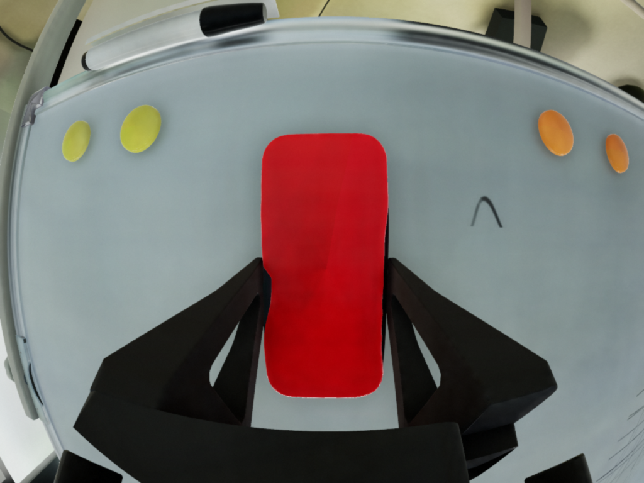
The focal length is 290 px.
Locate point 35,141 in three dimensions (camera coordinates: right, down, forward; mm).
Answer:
(-230, -81, 136)

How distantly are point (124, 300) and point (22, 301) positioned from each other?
134mm

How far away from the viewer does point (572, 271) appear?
4.83 inches

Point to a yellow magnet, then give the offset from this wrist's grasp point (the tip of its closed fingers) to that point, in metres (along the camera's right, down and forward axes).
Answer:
(133, 140), offset (-0.103, -0.066, 0.008)

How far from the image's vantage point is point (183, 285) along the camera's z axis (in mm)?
131

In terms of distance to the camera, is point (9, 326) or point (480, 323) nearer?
point (480, 323)

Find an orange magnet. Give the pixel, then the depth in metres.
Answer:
(560, 142), 0.115 metres

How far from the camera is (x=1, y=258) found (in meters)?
0.13

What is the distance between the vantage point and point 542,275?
0.12 metres

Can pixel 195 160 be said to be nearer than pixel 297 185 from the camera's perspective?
No

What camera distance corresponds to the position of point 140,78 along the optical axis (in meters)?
0.13

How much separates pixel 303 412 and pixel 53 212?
0.677 ft

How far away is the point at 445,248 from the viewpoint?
12.6 centimetres

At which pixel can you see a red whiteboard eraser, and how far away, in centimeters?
(319,348), 10.6 centimeters

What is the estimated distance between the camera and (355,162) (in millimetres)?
105

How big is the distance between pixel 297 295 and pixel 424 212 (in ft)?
0.23

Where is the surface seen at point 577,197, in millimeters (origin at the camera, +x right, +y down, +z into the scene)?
(153, -26, 122)

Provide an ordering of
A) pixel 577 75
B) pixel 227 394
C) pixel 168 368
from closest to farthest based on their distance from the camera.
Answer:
pixel 168 368 → pixel 227 394 → pixel 577 75

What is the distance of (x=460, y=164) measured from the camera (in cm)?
12.5

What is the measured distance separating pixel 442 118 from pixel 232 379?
0.15m

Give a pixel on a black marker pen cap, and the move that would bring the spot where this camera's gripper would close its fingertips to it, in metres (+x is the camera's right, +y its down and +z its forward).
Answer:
(246,15), offset (-0.039, -0.125, -0.008)
